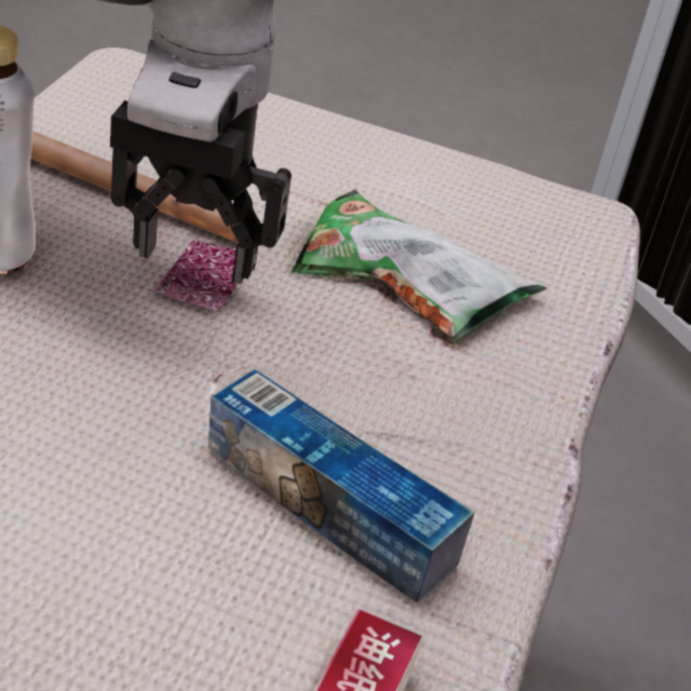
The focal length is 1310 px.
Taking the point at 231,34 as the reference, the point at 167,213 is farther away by 25 centimeters.
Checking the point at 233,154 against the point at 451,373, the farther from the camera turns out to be the point at 451,373.
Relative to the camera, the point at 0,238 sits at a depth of 102 centimeters.
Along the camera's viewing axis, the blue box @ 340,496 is 86 centimeters out.
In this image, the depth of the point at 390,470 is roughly 87 centimeters.
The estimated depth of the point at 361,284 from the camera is 112 centimeters.
